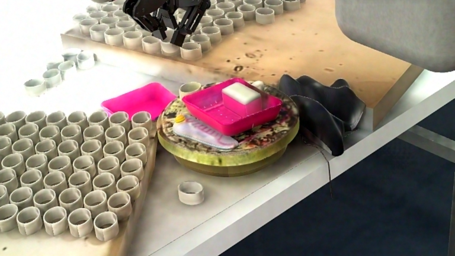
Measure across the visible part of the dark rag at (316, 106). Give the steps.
True size: about 13.3 cm
Edges: (277, 87), (356, 126)
Size in pixels = sqrt((356 - 277)^2 + (126 - 87)^2) = 88 px
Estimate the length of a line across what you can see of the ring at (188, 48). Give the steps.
True size: about 3.3 cm
Edges: (180, 50), (201, 50)
Size in pixels = 201 - 180 = 21 px
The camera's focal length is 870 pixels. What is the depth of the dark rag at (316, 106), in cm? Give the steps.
Depth = focal length * true size / size in pixels = 870 * 13.3 / 88 = 131.5 cm
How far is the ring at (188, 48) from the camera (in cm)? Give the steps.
Depth = focal length * true size / size in pixels = 870 * 3.3 / 21 = 136.7 cm
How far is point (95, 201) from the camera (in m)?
1.10
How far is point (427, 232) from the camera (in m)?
2.26
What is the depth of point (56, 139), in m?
1.21
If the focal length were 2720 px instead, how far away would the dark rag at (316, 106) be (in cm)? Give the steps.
Depth = focal length * true size / size in pixels = 2720 * 13.3 / 88 = 411.1 cm
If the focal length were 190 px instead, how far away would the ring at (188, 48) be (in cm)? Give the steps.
Depth = focal length * true size / size in pixels = 190 * 3.3 / 21 = 29.9 cm
